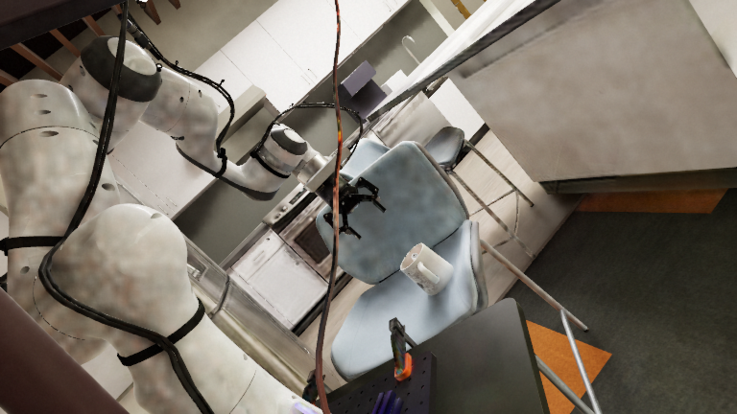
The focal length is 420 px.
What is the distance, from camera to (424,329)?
38.30 inches

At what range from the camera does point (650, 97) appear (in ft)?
4.515

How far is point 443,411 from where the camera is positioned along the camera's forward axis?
514 millimetres

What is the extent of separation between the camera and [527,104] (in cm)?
184.1

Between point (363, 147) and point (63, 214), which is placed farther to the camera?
point (363, 147)

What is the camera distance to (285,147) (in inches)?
36.27

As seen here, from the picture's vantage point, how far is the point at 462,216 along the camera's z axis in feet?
4.071

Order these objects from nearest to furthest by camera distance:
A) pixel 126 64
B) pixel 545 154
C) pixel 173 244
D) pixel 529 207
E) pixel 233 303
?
pixel 173 244 → pixel 126 64 → pixel 233 303 → pixel 545 154 → pixel 529 207

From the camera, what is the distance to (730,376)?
1011 mm

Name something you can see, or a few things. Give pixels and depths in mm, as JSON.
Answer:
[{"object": "white mug", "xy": [439, 274], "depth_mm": 1026}, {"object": "blue chair", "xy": [446, 148], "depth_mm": 2059}]

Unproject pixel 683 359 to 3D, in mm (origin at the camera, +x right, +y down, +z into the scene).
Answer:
(845, 410, 1118)

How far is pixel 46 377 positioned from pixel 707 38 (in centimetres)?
150.5

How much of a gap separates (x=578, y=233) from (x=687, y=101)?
710 mm

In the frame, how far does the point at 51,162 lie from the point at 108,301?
191 mm

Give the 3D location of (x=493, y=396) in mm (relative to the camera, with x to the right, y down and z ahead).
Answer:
(143, 217, 477)

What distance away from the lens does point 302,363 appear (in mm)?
1911

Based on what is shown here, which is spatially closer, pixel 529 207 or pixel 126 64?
pixel 126 64

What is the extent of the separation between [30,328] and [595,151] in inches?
76.52
